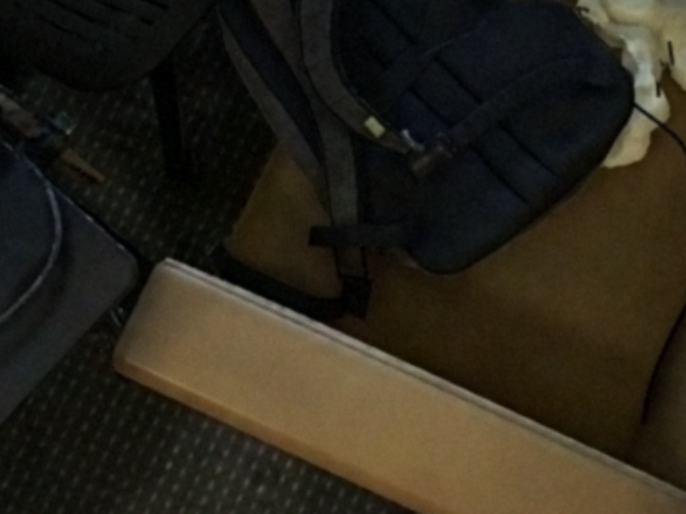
In terms of distance to the camera, which is greater: the point at x=184, y=248 or the dark backpack at pixel x=351, y=40?
The point at x=184, y=248
In terms of distance to the camera, which is greater: the point at x=351, y=60 or the point at x=28, y=465?
The point at x=28, y=465
In terms of distance to the camera, which is greater: the point at x=306, y=342 or the point at x=270, y=296?
The point at x=270, y=296
